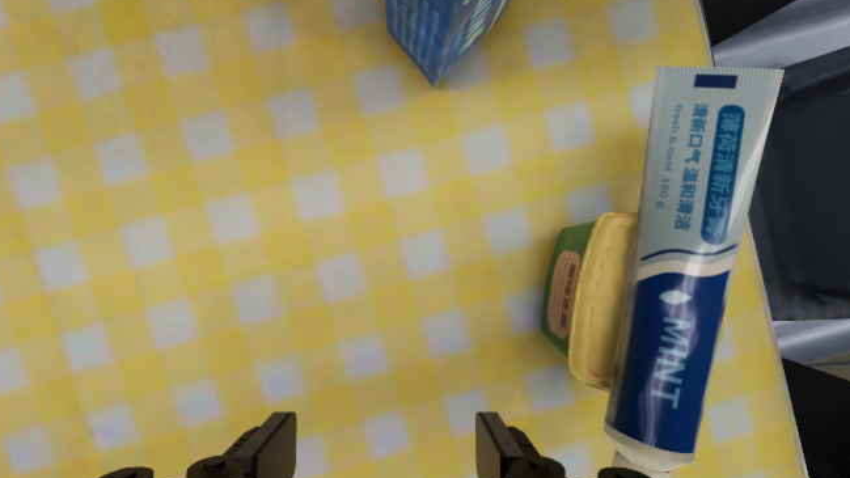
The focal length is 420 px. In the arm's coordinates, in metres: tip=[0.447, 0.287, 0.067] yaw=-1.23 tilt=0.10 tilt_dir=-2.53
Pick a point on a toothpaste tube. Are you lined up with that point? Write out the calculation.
Toothpaste tube: at (651, 388)
Going straight down, the gripper lands at: (390, 340)
Gap right in the picture ≈ 0.111 m
Gap up in the picture ≈ 0.006 m (measured parallel to the ground, though from here the point appears below the landing spot)
Picture right, in the arm's axes = (cos(yaw), sin(yaw)) = (cos(-1.23), sin(-1.23)) = (0.334, -0.942)
Picture up, in the arm's axes = (-sin(yaw), cos(yaw)) = (0.942, 0.334)
Move = gap right × picture right + gap up × picture up = 0.111 × (0.334, -0.942) + 0.006 × (0.942, 0.334) = (0.043, -0.103) m
Target = tip + move = (0.447, 0.287) + (0.043, -0.103) = (0.490, 0.184) m
Length of the move = √(0.043² + (-0.103)²) = 0.112 m
Lined up (within 0.02 m)? 0.112 ≥ 0.02, so no
